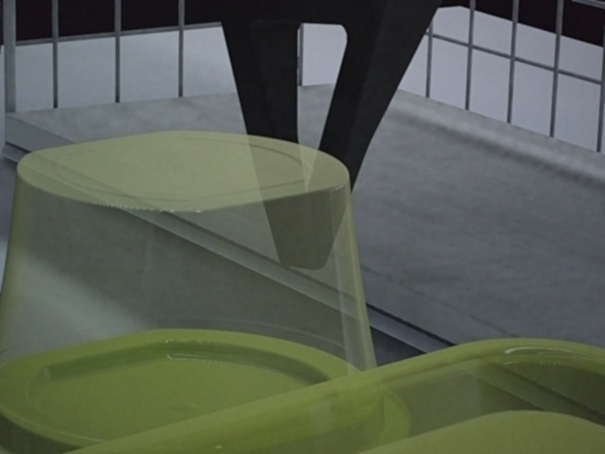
From this vantage point, how far off is pixel [456, 230]? Tell me briefly. Seen from the camera, pixel [456, 230] lies at a depth of 26.1 in.
Is pixel [510, 96] less than 40 in out from the lens? Return a boolean. true
Find the real distance, not the image one, between pixel [431, 156] and pixel [456, 230]. Tell me briefly. A string stretched from pixel [431, 156] to pixel [456, 230] would measure 3.6 in.
Compare the depth of pixel [556, 253] and pixel [407, 101]. Which is farther? Tell me briefly. Of pixel [556, 253] and pixel [407, 101], the more distant from the viewpoint is pixel [407, 101].
Looking at this photo, what's the depth of pixel [546, 232]? Tell me briefly. From the lens, pixel [546, 232] is about 26.2 in away.
In this picture, how far from the camera is pixel [431, 156]? Tell me briefly. Along the camera's viewing axis, pixel [431, 156] is 29.7 in out.
